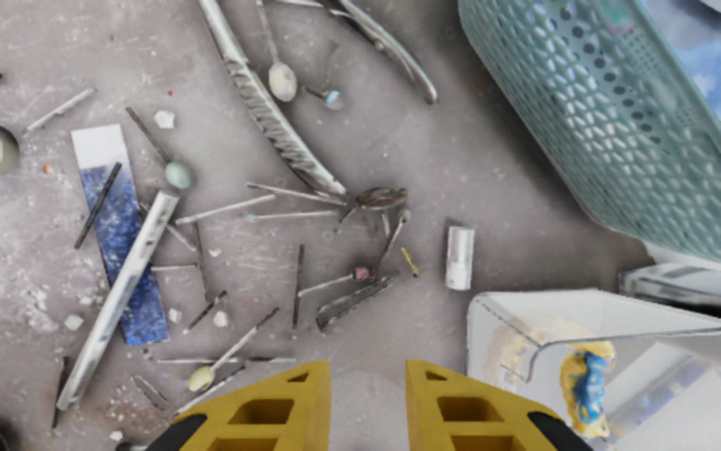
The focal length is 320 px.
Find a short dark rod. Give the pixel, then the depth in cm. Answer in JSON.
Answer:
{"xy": [104, 192], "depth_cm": 14.3}

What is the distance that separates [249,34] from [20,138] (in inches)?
4.46

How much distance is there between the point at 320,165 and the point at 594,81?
0.338ft

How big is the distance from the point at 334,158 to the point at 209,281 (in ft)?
0.280

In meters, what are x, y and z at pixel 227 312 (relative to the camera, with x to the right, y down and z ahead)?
(-0.066, 0.043, 0.157)

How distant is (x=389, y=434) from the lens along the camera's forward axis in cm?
17.0

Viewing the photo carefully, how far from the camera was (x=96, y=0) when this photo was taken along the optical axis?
138mm

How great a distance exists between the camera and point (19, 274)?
0.490 ft

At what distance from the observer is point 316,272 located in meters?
0.157

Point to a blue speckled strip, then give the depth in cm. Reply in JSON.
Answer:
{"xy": [118, 220], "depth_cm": 14.7}

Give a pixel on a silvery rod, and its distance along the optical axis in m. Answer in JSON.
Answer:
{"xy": [148, 245], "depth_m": 0.141}

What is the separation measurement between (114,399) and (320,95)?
0.181 m

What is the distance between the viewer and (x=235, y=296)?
0.156m

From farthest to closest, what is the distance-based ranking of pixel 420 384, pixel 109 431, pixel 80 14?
pixel 109 431, pixel 80 14, pixel 420 384

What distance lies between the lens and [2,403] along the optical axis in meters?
0.156

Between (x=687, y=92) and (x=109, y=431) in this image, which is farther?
(x=109, y=431)

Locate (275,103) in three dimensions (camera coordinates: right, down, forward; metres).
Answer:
(-0.038, -0.054, 0.140)

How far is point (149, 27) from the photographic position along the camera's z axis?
0.140 meters

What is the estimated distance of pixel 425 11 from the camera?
0.479ft

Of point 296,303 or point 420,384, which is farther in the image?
point 296,303
